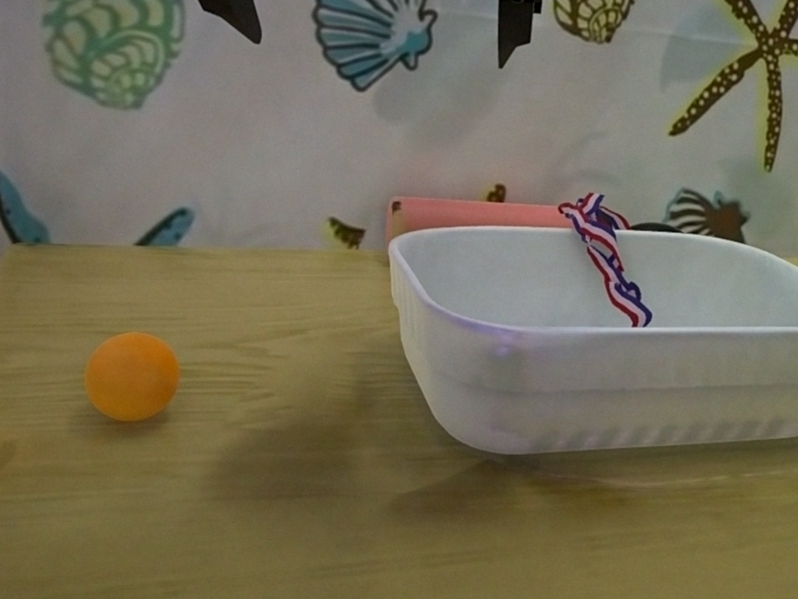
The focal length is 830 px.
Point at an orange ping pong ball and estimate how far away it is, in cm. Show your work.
Location: (129, 390)
Opposite edges: (131, 332), (131, 420)
Size in the image = 420 − 332 = 88 px
True size ≈ 4.0 cm
Distance from the camera = focal length × true size / size in the image = 830 × 4.0 / 88 = 37.7 cm
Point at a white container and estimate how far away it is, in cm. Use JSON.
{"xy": [739, 322], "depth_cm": 54.9}
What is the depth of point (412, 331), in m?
0.411
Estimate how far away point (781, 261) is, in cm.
52.1
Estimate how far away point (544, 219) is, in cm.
65.0
